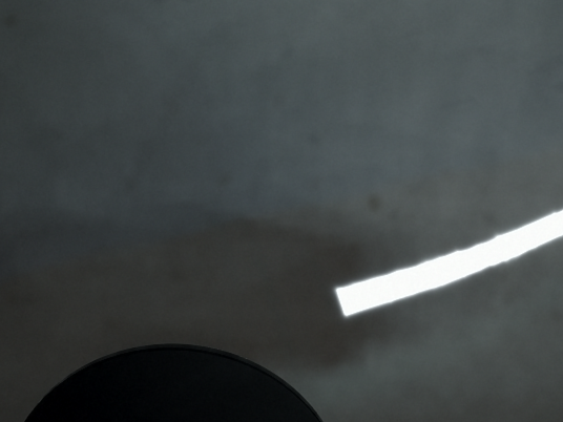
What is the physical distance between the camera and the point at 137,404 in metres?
0.142

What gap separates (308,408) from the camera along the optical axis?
143 mm

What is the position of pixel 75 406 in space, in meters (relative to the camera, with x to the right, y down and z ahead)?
(-0.033, 0.032, 0.143)

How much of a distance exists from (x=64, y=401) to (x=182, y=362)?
0.066ft

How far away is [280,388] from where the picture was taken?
0.142 m

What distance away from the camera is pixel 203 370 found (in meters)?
0.141

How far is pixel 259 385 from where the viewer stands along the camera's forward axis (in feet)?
0.466

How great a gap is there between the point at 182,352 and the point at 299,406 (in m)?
0.021

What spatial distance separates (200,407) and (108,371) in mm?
16

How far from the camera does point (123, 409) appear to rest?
14.2 cm

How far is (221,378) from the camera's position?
142mm

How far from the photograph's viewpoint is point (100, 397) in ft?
0.466

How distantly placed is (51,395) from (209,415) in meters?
0.026

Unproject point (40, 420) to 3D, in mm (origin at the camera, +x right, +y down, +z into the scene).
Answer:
(-39, 34, 143)

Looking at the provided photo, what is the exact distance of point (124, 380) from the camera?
0.465 feet

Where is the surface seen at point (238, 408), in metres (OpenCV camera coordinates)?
(-0.007, 0.032, 0.142)
